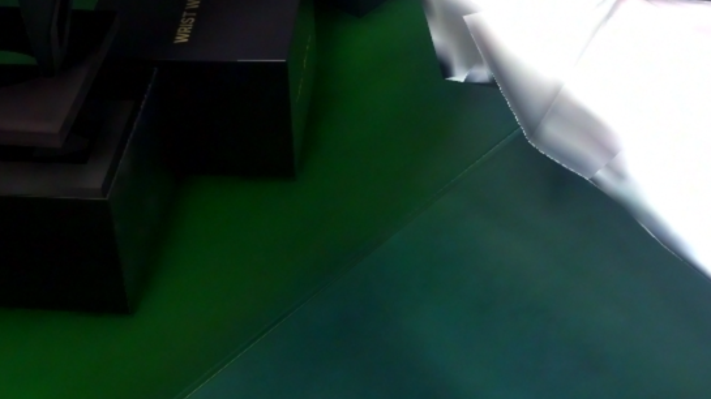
Prompt: Point column 535, row 80 to point column 288, row 251, how far in cm? Return JSON.
Response: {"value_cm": 12.9}

Prompt: So how far away from us is point column 288, row 251 in this picture in cm? Return JSON.
Response: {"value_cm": 58.3}

Prompt: How far would I have to move to get from point column 440, row 89 to point column 67, row 80 in a straight line in cm? Return JSON.
Response: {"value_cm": 23.0}

Prompt: Is point column 440, row 89 in excess of 40 centimeters from the lens? Return JSON.
Response: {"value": true}

Prompt: Estimate the camera's range to point column 705, row 325. Report lengths in cm. Return JSON.
Response: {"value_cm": 54.0}

Prompt: Which sits closer to the camera, point column 67, row 80 or point column 358, row 64, in this frame? Return JSON.
Response: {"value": "point column 67, row 80"}

Prompt: is point column 372, row 381 closer than 100 centimeters to the camera
Return JSON.
Response: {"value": true}

Prompt: Now find how far point column 705, row 325 is from point column 358, row 64. Report lengths in cm. Return JSON.
Response: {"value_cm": 24.0}

